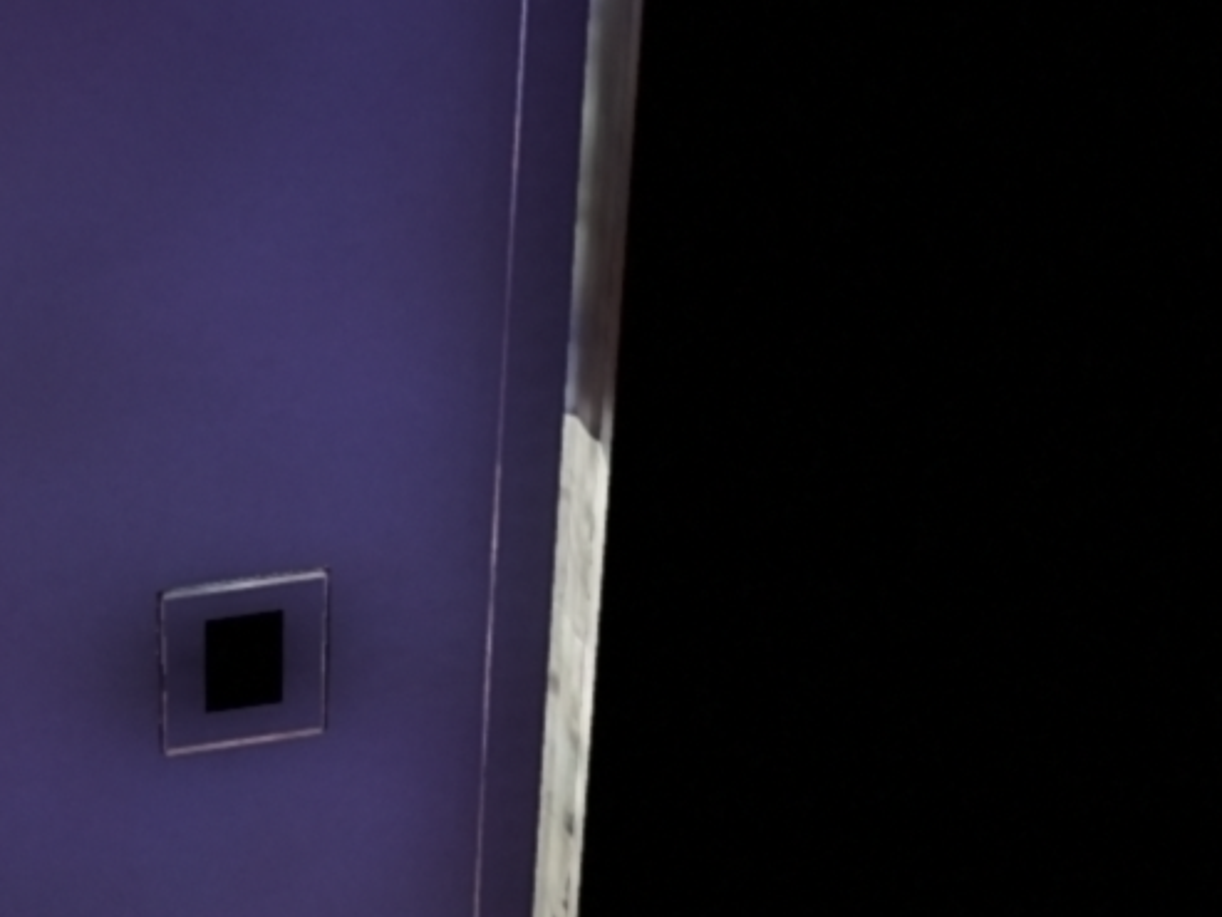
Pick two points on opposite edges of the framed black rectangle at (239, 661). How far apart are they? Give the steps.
True size ≈ 3.7 cm
Endpoints: (205, 661), (282, 661)
Apparent size = 282 - 205 = 77 px
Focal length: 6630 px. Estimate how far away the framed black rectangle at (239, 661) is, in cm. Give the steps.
Depth = focal length × true size / apparent size = 6630 × 3.7 / 77 = 318.6 cm
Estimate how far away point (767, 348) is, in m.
2.861
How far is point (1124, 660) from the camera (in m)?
3.100
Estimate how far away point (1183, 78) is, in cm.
276.6
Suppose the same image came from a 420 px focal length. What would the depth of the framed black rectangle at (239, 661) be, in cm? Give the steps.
Depth = focal length × true size / apparent size = 420 × 3.7 / 77 = 20.2 cm
